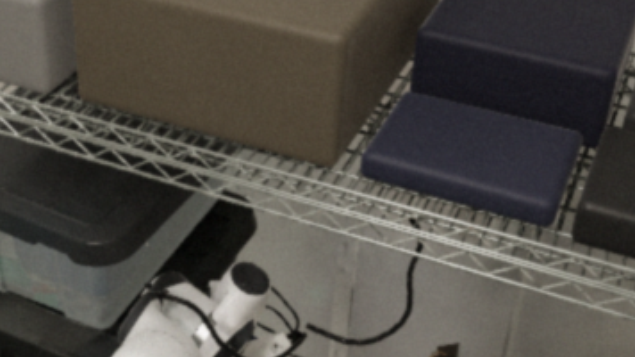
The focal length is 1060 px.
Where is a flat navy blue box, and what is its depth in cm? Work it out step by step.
Location: (498, 165)
Edge pixels: (378, 129), (568, 181)
Apparent span = sqrt((568 - 378)^2 + (181 - 129)^2) = 197 px
Actual span ≈ 23.7 cm
Depth = focal length * actual span / apparent span = 1060 * 23.7 / 197 = 127.5 cm
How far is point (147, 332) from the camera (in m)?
1.453
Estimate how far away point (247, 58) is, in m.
1.297
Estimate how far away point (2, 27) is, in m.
1.439
